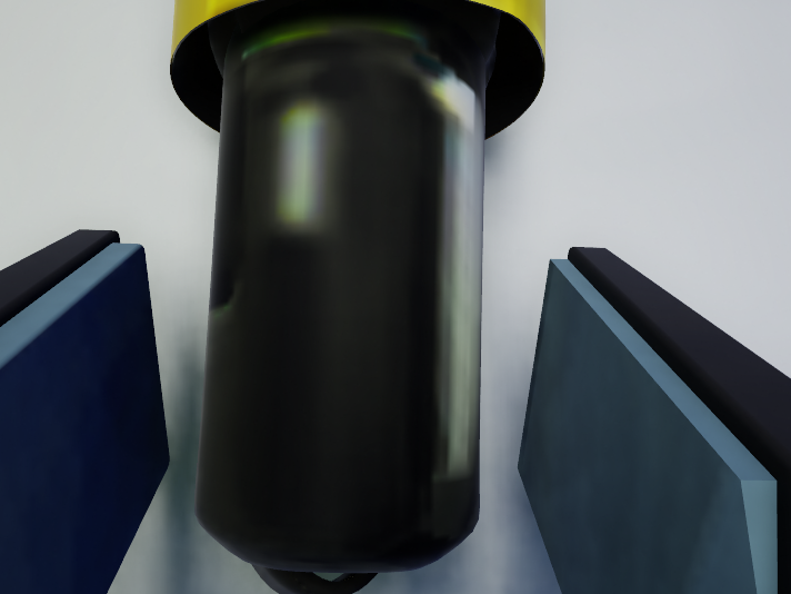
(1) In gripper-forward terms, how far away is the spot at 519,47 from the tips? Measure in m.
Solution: 0.026 m.
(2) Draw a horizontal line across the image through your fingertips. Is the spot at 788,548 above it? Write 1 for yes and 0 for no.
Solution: 0.
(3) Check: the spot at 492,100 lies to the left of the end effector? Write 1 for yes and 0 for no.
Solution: 0
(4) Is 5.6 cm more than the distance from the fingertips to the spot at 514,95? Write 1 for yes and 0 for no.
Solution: 1
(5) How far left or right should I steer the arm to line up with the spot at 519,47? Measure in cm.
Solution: Right 2.4 cm.
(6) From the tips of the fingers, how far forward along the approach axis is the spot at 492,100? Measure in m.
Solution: 0.029 m.
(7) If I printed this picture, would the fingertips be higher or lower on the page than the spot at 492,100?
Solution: Lower.
